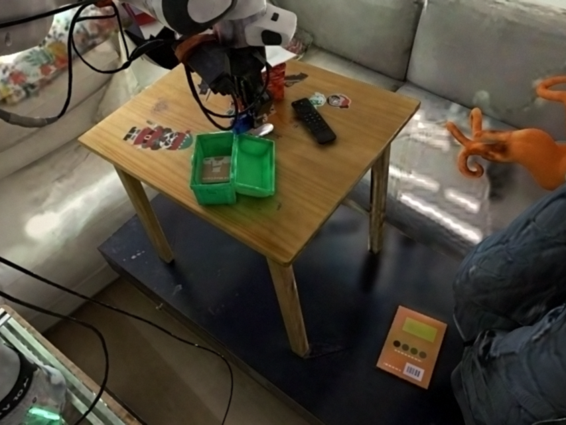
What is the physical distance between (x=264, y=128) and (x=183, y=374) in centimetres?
104.5

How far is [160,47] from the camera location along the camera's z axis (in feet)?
7.103

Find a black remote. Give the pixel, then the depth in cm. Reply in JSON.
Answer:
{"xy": [305, 113], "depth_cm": 96.6}

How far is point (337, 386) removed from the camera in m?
1.129

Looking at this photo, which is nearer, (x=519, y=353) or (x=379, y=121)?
(x=519, y=353)

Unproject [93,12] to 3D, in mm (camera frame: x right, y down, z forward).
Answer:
(-801, -842, 1825)

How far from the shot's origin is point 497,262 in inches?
26.60

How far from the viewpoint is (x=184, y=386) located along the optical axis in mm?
1557

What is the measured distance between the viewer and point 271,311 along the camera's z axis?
1.274 meters

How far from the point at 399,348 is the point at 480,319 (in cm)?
39.7

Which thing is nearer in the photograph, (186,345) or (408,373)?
(408,373)

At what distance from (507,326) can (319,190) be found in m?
0.410

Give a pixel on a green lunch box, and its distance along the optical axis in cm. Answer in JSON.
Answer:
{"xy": [257, 157], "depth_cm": 90.4}

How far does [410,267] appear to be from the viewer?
132.9 centimetres

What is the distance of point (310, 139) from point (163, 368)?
110.9cm

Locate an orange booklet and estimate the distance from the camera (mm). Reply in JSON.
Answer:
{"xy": [401, 348], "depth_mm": 1172}

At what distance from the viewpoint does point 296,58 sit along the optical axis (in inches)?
78.49

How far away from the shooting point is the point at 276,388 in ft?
3.826

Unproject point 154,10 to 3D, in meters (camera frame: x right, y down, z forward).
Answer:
(-0.177, -0.278, 0.597)

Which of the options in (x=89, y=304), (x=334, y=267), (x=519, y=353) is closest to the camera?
(x=519, y=353)
